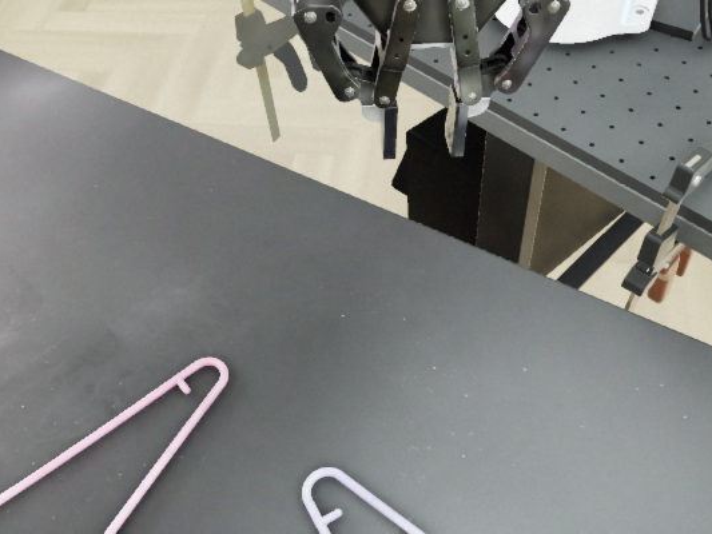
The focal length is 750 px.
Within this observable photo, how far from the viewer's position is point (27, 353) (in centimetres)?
68.2

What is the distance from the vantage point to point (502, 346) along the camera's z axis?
0.646 meters

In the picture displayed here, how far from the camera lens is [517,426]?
0.599 m

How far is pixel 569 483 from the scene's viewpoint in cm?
56.7

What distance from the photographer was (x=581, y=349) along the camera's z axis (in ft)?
2.092

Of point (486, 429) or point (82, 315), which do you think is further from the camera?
point (82, 315)

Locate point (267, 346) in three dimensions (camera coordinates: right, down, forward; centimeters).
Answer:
(-7.7, 7.0, 66.6)

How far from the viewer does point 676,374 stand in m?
0.616

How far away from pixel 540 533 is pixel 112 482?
1.087ft

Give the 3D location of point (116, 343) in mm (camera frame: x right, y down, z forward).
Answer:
(-213, 69, 680)

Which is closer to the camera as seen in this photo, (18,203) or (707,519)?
(707,519)

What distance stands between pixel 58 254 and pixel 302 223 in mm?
242

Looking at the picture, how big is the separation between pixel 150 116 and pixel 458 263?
40.7 centimetres

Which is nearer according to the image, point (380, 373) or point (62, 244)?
point (380, 373)

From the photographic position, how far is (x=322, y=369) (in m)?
0.647

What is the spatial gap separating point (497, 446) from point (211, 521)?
0.745 ft

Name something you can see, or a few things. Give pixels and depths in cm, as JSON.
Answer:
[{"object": "pink coat hanger", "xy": [27, 482], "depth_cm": 60.1}, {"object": "purple coat hanger", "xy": [412, 529], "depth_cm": 55.0}]

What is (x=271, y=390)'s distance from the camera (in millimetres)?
638
